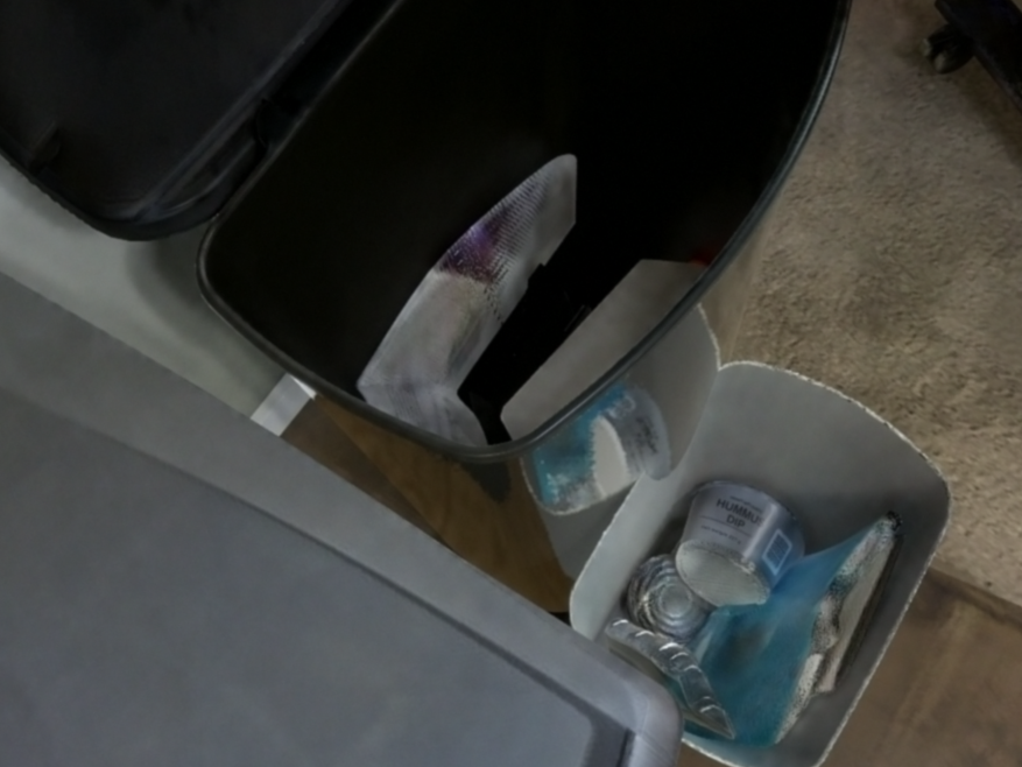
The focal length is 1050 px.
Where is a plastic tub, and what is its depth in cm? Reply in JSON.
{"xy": [740, 543], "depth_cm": 91.4}
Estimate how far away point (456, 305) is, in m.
0.890
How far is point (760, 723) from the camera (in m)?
0.828
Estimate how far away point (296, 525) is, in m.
0.463
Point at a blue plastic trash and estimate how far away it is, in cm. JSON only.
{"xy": [811, 649], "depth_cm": 78.8}
